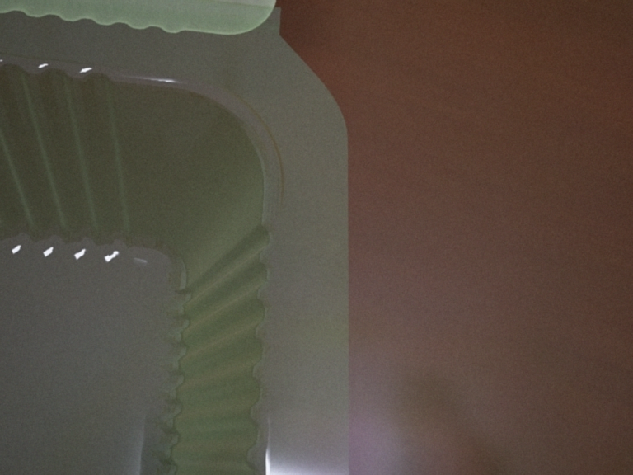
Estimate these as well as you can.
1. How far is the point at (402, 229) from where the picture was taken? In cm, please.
19.0 centimetres
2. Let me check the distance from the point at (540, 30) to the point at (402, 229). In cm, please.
7.9 centimetres
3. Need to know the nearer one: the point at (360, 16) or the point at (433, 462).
the point at (433, 462)
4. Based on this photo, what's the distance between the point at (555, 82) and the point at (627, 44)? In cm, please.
2.9 centimetres
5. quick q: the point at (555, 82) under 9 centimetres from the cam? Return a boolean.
false
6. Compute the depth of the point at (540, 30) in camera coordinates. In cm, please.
21.8 centimetres
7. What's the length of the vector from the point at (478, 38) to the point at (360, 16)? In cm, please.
3.5 centimetres
